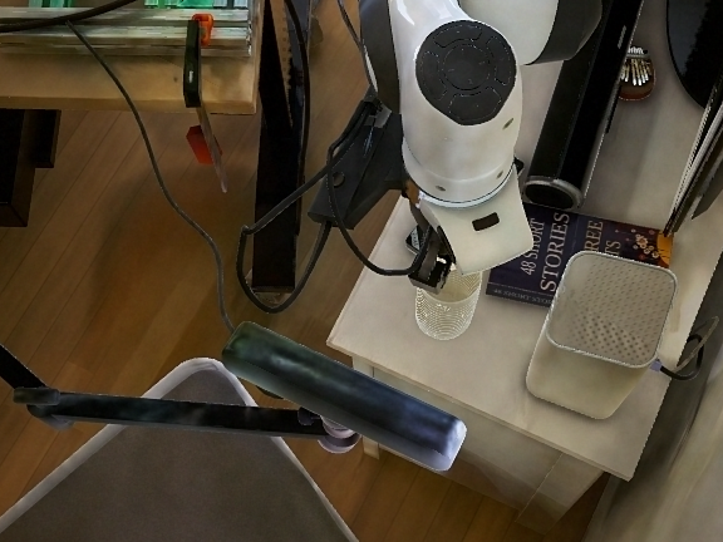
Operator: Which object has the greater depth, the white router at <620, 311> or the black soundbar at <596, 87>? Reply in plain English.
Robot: That's the black soundbar.
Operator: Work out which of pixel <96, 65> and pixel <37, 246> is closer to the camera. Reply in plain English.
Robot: Pixel <96, 65>, I think.
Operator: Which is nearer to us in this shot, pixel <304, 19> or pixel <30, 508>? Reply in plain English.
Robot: Pixel <30, 508> is closest.
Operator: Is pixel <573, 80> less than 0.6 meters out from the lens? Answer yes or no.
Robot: no
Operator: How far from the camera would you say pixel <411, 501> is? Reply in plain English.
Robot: Maybe 1.82 meters.
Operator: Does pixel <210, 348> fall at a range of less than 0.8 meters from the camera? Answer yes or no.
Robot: no
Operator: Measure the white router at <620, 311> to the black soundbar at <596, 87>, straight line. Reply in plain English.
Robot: Roughly 0.32 meters.
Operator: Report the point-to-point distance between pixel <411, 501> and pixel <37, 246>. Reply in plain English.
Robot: Roughly 0.78 meters in a straight line.
